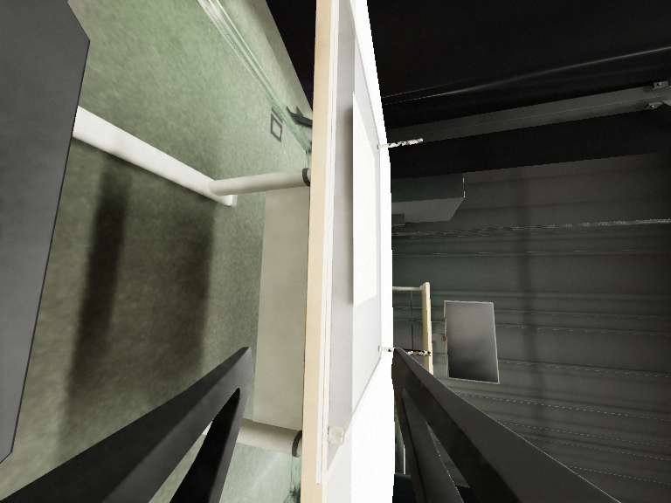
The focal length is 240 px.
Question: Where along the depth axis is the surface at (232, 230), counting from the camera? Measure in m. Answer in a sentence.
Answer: In camera coordinates, the surface at (232, 230) has a depth of 0.927 metres.

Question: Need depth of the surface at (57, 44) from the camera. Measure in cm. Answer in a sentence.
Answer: The surface at (57, 44) is at a depth of 28.4 centimetres.

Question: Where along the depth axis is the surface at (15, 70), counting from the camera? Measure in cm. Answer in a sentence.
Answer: The estimated depth of the surface at (15, 70) from the camera is 25.3 centimetres.

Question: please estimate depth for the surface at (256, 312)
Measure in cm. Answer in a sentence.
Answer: In this image, the depth of the surface at (256, 312) is roughly 105.8 centimetres.

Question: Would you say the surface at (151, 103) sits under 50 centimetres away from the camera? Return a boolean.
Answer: False

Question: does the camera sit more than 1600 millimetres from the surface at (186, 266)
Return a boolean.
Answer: False

